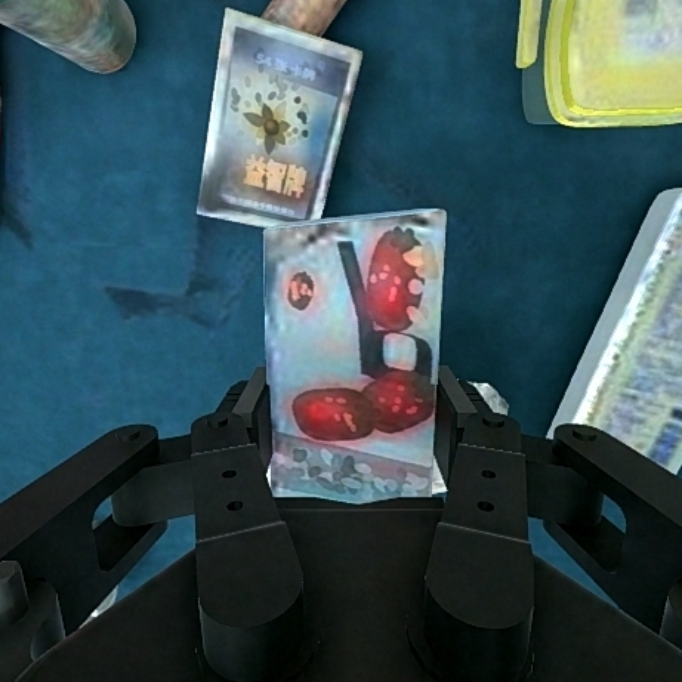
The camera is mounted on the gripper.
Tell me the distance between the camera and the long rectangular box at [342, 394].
13.4 cm
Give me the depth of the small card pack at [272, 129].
21.1 cm
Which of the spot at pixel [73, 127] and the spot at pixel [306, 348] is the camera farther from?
The spot at pixel [73, 127]
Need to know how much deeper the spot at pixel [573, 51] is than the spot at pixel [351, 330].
5.2 cm
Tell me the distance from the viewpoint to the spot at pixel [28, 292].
27.1 cm
